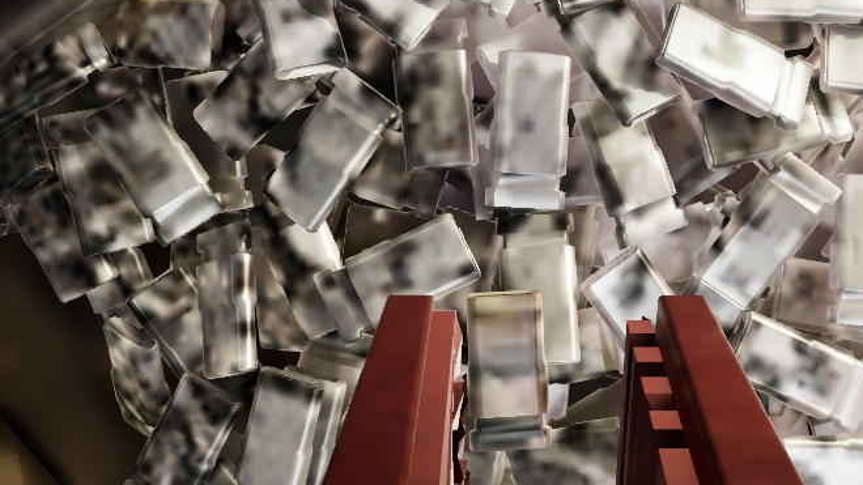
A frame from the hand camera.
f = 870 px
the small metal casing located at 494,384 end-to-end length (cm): 1.7
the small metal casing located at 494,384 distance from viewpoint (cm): 9.2
